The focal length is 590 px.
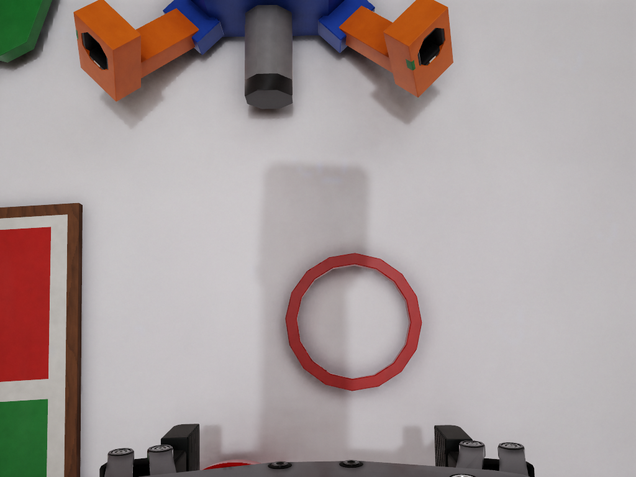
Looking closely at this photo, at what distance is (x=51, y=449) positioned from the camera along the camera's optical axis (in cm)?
23.8

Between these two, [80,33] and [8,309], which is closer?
[80,33]

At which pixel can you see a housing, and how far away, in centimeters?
(153, 44), 24.6 centimeters

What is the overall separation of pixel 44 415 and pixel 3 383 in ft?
0.072

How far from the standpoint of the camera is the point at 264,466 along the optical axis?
13.0 cm

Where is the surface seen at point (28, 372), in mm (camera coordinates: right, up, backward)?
(-120, -55, -243)

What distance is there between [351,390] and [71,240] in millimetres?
135

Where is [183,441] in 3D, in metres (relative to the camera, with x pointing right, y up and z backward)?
(-0.038, -0.057, -0.166)

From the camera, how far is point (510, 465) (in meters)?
0.140

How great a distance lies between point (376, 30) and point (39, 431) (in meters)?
0.217

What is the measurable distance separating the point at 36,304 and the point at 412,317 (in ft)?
0.519

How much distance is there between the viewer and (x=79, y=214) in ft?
0.837

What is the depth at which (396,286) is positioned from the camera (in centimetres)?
24.9

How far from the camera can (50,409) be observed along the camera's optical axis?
0.241 metres

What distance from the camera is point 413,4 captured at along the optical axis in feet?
0.730

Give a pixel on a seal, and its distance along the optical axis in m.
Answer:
(292, 320), 0.245 m

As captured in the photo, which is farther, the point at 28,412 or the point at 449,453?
the point at 28,412

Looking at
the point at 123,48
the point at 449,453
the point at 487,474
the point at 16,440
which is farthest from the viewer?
the point at 16,440

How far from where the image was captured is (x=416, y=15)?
8.66 inches
